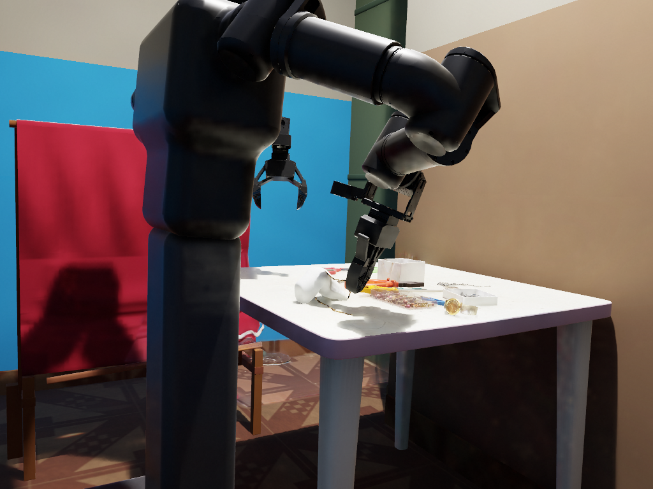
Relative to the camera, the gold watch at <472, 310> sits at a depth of 1.06 meters.
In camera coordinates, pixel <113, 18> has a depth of 2.37 meters.
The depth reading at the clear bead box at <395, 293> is 1.21 meters.
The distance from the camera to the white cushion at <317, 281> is 1.14 meters.
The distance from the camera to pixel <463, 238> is 1.77 meters.
